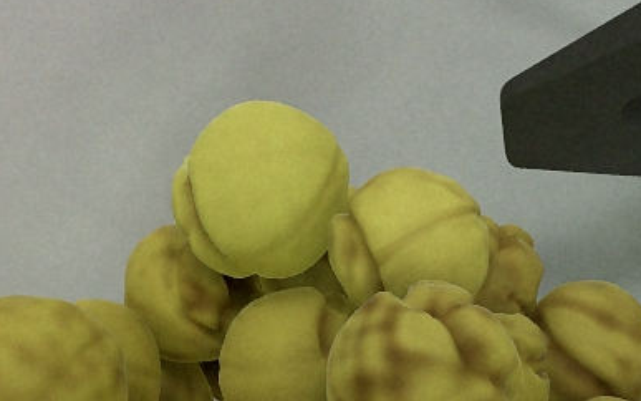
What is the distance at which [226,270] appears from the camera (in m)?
0.159

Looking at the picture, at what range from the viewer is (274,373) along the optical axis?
0.154 m

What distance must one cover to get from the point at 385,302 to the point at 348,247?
0.051 feet

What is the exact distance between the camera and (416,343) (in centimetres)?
13.3

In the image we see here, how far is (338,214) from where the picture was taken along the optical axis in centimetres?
15.7

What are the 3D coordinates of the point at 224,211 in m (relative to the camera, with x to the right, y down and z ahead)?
(-0.011, 0.001, 0.152)

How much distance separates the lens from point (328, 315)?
0.160 metres

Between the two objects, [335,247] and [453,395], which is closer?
[453,395]

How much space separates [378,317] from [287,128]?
2.9 centimetres

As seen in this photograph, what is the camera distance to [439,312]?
0.137m

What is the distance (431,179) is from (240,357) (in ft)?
0.105

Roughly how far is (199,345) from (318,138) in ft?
0.109

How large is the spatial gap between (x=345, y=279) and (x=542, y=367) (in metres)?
0.026

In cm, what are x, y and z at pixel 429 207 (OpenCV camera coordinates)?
(1.3, 0.1, 14.9)

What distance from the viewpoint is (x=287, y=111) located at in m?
0.157

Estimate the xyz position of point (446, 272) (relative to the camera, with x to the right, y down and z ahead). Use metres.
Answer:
(0.014, 0.008, 0.148)

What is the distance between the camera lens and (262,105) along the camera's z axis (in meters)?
0.158

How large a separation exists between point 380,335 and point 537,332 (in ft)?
0.097

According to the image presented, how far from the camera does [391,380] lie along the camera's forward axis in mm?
133
